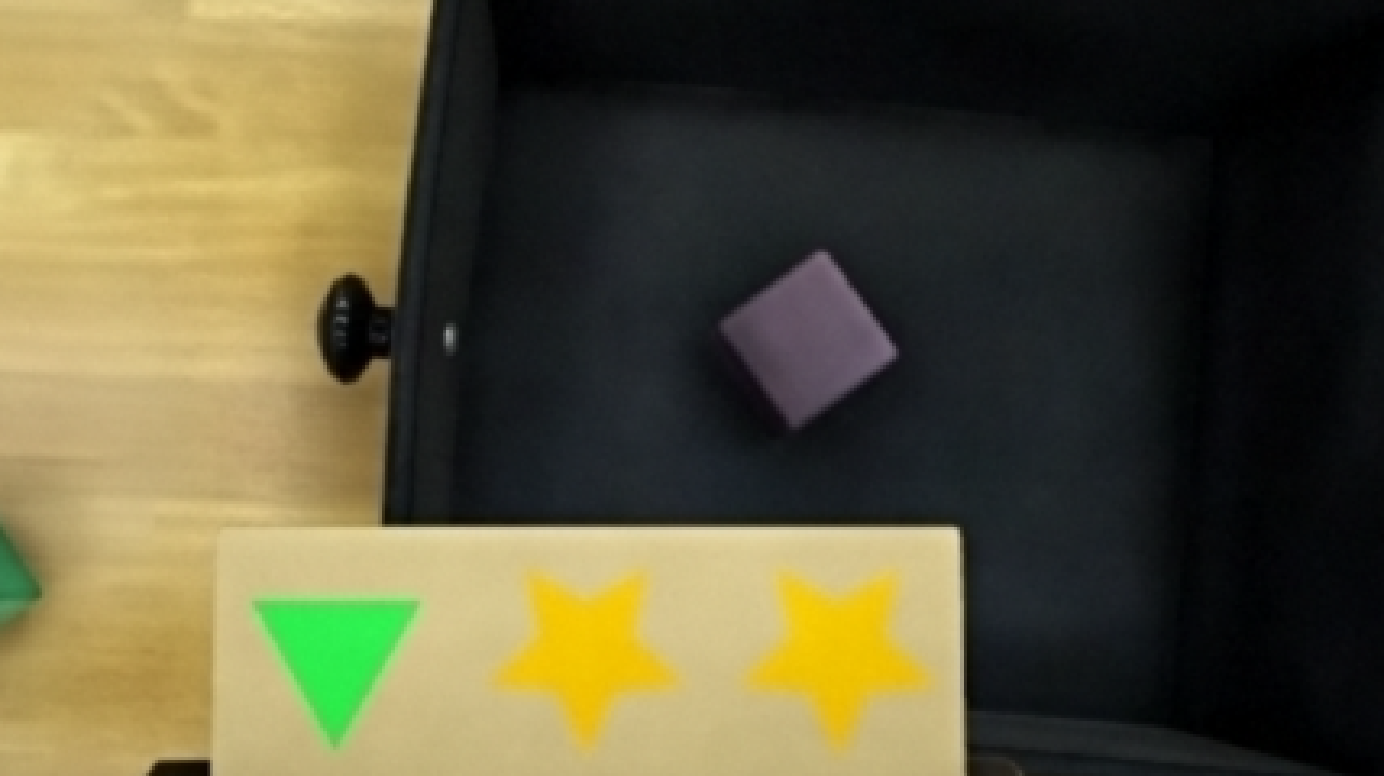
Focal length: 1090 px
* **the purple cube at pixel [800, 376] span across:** 3.0 centimeters
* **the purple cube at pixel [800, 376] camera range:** 20.3 centimeters
